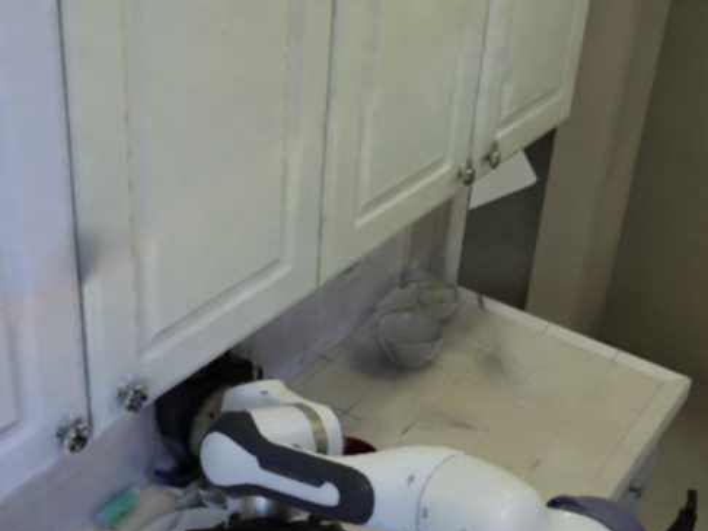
Would a 0.3 m slot accommodate the bowl located at <405, 334> widthwise? Format: JSON -> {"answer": true}
distance from camera to the cabinet door located at <207, 222>? [m] Format: JSON -> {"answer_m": 1.15}
How far does the small bowl located at <429, 298> lie from the point of view of this shot? [m] Format: JSON -> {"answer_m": 2.28}
Camera-to-bowl located at <405, 334> range? [m] Format: JSON -> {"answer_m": 2.16}
Distance of the small bowl located at <429, 298> relative to the bowl located at <405, 334>? [m] Format: JSON -> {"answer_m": 0.15}
